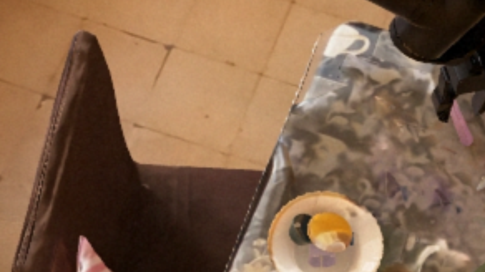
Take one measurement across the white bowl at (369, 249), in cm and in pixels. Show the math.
True size ≈ 15.6 cm
Edges: (269, 233), (381, 256)
Apparent size = √((381 - 269)² + (256 - 233)²) = 114 px
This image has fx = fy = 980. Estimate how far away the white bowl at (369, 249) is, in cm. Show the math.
Depth = focal length · true size / apparent size = 980 · 15.6 / 114 = 134.1 cm
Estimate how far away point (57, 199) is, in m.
1.287
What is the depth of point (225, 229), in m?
1.683
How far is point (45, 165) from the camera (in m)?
1.293
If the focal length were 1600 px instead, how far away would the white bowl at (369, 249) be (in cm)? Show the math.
Depth = focal length · true size / apparent size = 1600 · 15.6 / 114 = 218.9 cm
